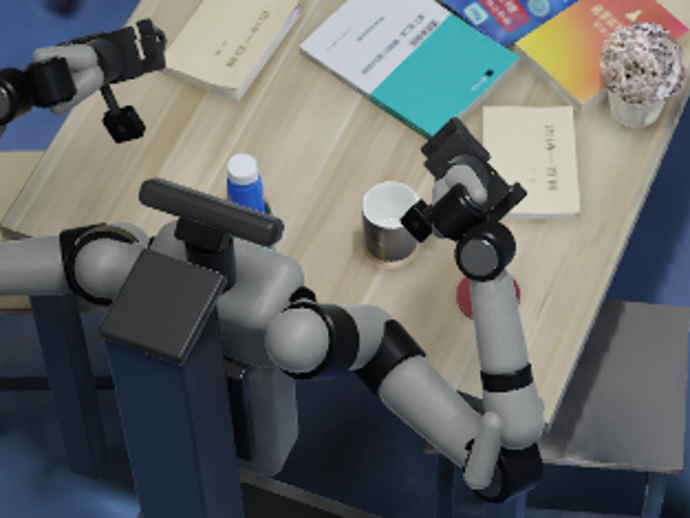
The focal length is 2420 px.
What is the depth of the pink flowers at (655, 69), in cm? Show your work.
Real span ≈ 12.5 cm
Opposite edges: (606, 84), (683, 61)
Apparent span = √((683 - 606)² + (84 - 61)²) = 80 px
Distance = focal length × real span / apparent span = 2420 × 12.5 / 80 = 378.1 cm
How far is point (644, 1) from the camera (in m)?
3.734
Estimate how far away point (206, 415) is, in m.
2.998
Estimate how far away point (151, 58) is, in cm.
312.5
